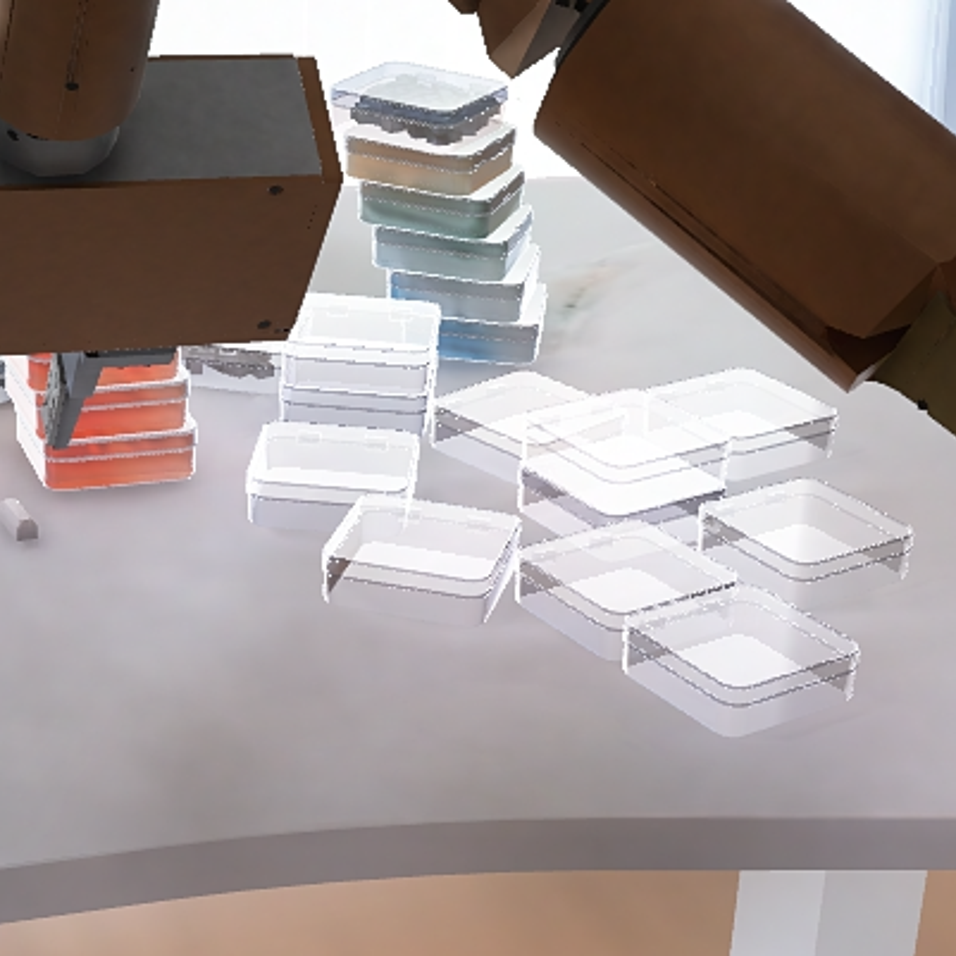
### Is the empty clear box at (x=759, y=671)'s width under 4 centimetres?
nope

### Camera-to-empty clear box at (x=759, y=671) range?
About 79.3 centimetres.

